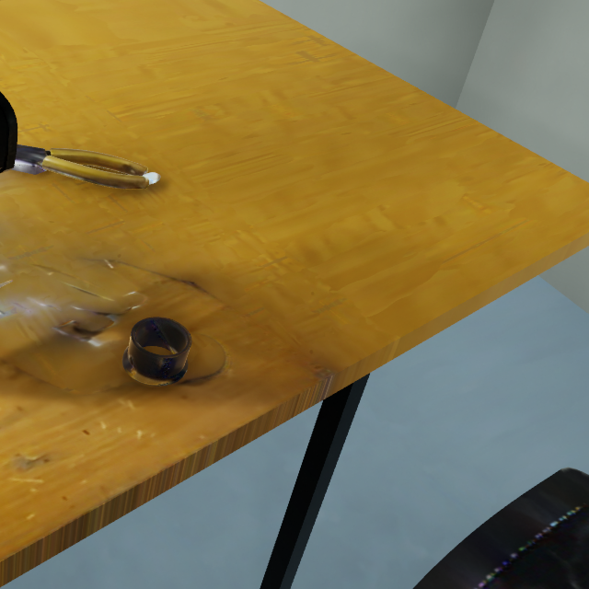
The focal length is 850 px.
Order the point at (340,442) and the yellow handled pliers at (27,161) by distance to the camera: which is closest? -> The yellow handled pliers at (27,161).
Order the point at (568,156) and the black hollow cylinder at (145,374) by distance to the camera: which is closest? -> The black hollow cylinder at (145,374).
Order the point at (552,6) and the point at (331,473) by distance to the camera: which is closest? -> The point at (331,473).
